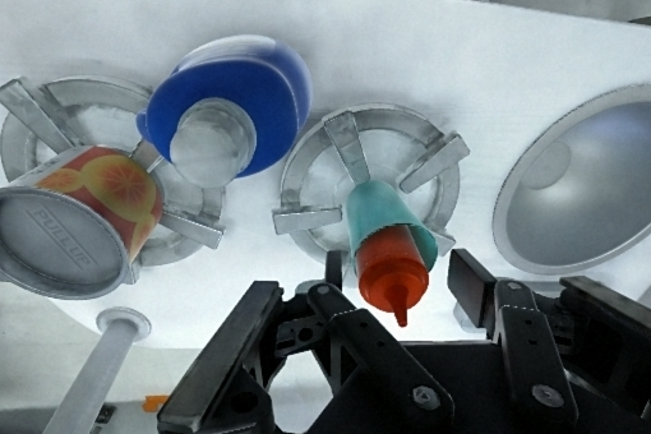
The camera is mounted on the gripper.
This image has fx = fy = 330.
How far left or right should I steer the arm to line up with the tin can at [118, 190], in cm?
left 14.1
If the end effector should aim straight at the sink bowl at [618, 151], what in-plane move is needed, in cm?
right 22.5 and up 4.0
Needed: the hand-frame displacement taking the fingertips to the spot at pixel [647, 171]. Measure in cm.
right 24.3, up 2.5 and forward 13.4
